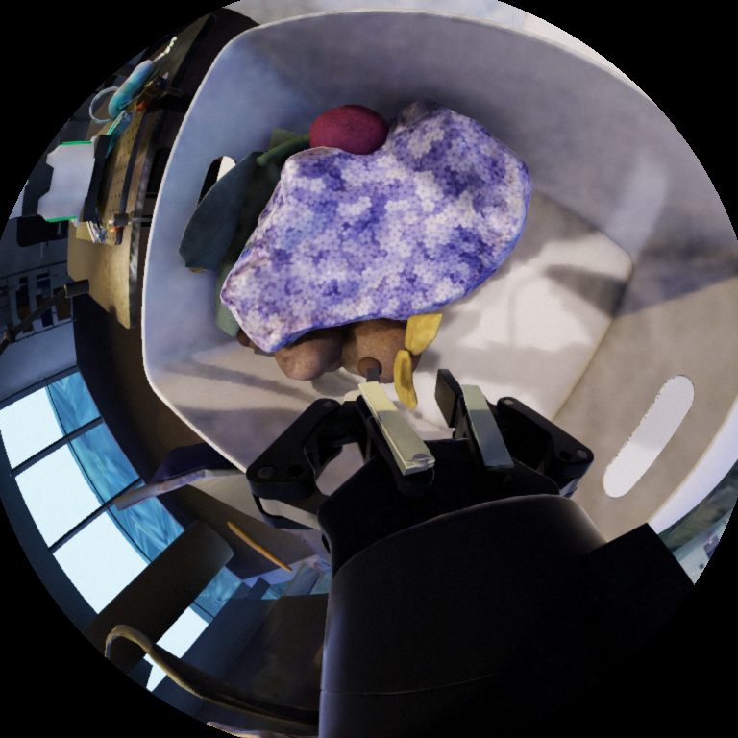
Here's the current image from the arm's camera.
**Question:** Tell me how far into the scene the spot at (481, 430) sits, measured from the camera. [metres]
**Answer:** 0.090 m

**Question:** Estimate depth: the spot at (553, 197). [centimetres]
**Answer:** 16.5 cm

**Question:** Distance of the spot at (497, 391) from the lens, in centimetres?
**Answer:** 25.2 cm

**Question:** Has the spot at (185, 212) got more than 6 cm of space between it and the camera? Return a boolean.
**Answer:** True

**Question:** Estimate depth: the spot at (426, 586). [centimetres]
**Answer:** 3.2 cm

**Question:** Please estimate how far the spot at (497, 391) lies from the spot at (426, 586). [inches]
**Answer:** 9.9 in

